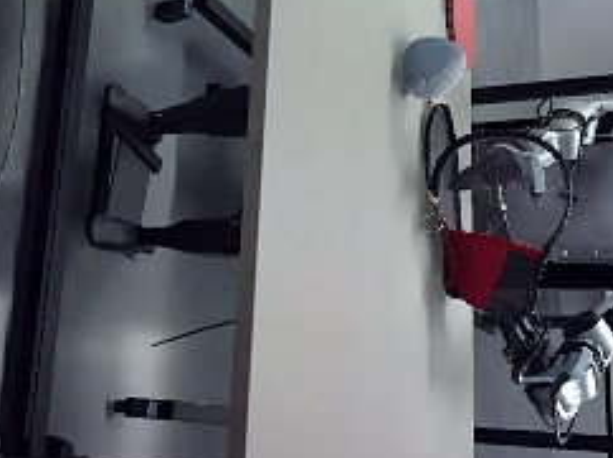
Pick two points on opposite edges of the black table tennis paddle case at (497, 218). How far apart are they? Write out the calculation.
Actual size ≈ 17.5 cm
Edges: (425, 194), (556, 239)
Size in pixels = √((556 - 425)² + (239 - 194)²) = 139 px
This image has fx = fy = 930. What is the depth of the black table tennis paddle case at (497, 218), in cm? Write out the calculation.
Depth = focal length × actual size / size in pixels = 930 × 17.5 / 139 = 117.1 cm
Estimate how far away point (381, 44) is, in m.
1.13
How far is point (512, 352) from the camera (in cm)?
128.9
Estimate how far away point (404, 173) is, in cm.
117.7
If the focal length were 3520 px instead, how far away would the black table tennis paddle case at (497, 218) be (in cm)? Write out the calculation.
Depth = focal length × actual size / size in pixels = 3520 × 17.5 / 139 = 443.2 cm
